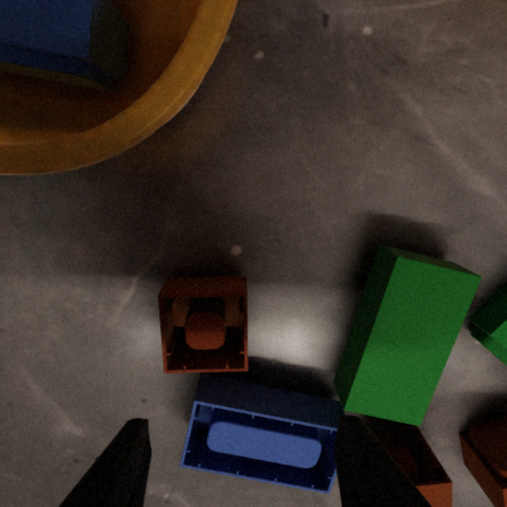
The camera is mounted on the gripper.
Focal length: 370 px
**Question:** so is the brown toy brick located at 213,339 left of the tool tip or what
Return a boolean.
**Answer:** true

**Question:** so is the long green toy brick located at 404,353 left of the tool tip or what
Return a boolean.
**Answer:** false

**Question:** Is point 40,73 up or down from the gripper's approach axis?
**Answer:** up

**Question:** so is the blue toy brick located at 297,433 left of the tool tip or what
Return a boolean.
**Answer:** false

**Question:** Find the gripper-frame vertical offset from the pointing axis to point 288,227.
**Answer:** 2.7 cm up

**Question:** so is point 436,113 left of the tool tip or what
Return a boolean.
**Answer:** false

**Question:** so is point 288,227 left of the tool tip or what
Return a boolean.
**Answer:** false

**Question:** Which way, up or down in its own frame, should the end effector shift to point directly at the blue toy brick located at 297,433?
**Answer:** down

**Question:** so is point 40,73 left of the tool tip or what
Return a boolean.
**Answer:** true

